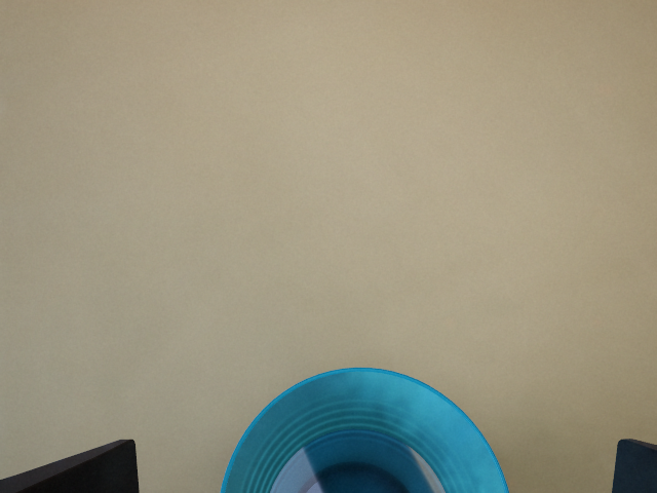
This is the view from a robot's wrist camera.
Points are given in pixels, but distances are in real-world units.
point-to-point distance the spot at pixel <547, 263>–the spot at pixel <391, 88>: 5.9 inches
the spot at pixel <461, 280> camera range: 10.7 inches
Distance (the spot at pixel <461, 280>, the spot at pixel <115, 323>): 6.7 inches
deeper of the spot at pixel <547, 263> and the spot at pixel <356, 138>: the spot at pixel <356, 138>
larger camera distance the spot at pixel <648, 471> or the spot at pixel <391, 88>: the spot at pixel <391, 88>
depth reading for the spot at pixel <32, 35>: 15.0 inches
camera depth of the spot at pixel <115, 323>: 10.3 inches
